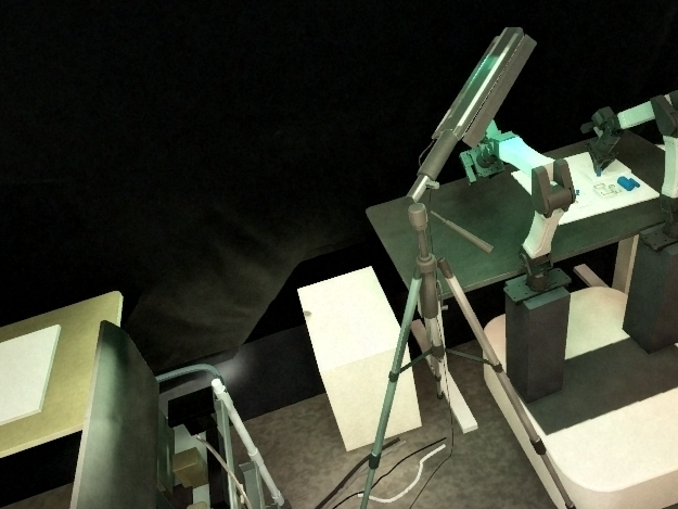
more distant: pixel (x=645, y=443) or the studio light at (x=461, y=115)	Pixel (x=645, y=443).
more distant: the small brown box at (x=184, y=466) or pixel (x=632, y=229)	Pixel (x=632, y=229).
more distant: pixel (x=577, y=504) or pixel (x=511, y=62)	Pixel (x=577, y=504).
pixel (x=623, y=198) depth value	1.9 metres.
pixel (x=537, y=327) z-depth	1.7 metres.
